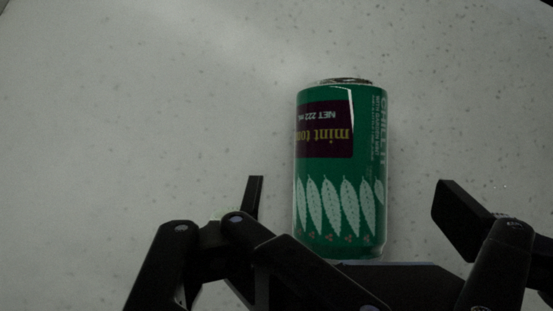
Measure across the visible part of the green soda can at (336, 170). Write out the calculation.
True size ≈ 5.4 cm
Edges: (293, 170), (387, 171)
Size in the image = sqrt((387 - 293)^2 + (171 - 170)^2) = 94 px
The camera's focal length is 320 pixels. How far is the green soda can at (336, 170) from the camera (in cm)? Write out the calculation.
Distance = focal length * true size / size in the image = 320 * 5.4 / 94 = 18.4 cm
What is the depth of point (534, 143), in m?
0.23
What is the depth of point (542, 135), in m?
0.23
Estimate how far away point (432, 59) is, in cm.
23.2
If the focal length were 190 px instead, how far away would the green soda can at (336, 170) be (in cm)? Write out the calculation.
Distance = focal length * true size / size in the image = 190 * 5.4 / 94 = 10.9 cm
